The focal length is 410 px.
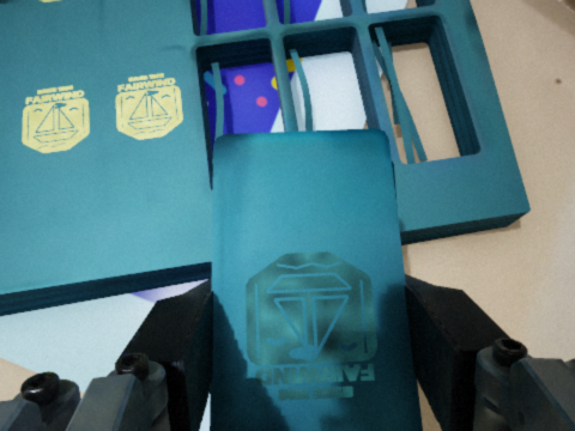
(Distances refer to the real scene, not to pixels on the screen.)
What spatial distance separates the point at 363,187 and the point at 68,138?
0.528 ft

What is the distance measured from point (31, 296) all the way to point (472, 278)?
214mm

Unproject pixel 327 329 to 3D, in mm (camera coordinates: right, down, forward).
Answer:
(10, 29, 104)

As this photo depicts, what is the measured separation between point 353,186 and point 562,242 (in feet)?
0.523

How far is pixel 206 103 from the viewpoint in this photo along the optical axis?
0.231 meters

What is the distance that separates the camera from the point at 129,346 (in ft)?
0.264

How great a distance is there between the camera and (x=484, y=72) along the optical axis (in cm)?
21.2

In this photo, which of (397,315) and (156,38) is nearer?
(397,315)

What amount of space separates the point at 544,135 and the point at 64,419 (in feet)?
0.835

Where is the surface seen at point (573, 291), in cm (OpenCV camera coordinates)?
(14.4, 3.8, 20.4)

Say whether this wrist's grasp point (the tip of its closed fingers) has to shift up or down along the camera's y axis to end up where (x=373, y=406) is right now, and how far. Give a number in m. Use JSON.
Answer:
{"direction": "down", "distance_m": 0.026}

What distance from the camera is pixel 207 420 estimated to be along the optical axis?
0.619 ft

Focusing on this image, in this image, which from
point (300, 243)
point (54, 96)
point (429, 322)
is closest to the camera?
point (429, 322)

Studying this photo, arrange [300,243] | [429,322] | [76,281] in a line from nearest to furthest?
[429,322] → [300,243] → [76,281]

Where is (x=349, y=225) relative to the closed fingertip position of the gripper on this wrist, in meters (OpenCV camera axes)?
(0.011, -0.018, -0.025)

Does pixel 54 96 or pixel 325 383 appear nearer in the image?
pixel 325 383

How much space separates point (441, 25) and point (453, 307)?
0.186 meters

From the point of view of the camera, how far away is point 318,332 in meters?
0.104

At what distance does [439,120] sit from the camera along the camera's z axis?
23.1cm

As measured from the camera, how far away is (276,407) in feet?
0.327

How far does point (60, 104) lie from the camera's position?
21.0cm

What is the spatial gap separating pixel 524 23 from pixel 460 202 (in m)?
0.139

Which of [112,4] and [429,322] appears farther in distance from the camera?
[112,4]

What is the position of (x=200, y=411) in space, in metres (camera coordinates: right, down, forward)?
(-0.018, 0.042, 0.087)

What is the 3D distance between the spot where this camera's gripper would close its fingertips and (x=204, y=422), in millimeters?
101

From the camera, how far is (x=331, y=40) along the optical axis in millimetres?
229

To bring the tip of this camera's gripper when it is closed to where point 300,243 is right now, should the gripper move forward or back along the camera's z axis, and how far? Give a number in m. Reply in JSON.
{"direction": "back", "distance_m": 0.026}
